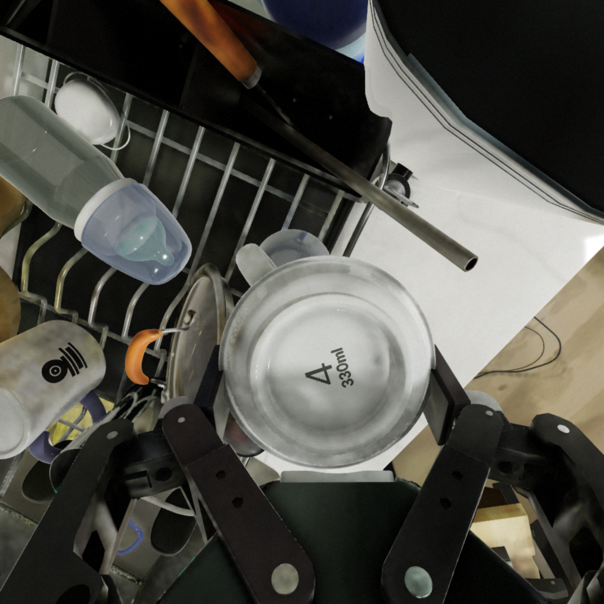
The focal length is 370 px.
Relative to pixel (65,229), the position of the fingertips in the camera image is lower.
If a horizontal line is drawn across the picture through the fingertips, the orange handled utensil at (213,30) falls above it.
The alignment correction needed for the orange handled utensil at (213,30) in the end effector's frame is 52 mm to the left and 127 mm up.
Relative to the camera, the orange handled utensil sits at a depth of 176 mm.
